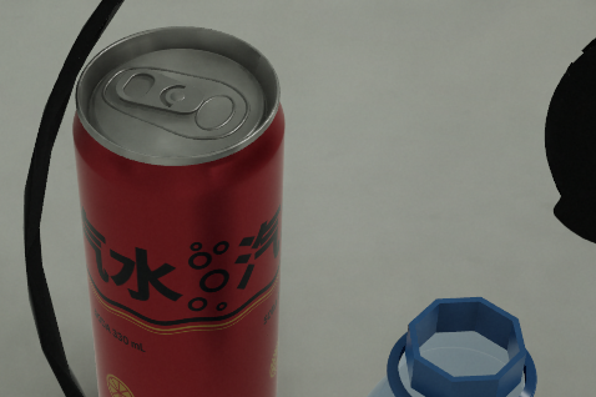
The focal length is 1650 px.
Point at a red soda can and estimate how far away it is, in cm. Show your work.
Position in the image: (149, 121)
Endpoints: (84, 260), (281, 260)
Span in the image = 281 − 84 = 197 px
Physical span ≈ 5.6 cm
Depth = focal length × physical span ÷ span in the image = 1650 × 5.6 ÷ 197 = 46.9 cm
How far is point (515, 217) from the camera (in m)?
0.60
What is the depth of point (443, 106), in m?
0.65
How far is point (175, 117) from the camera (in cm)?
43.0
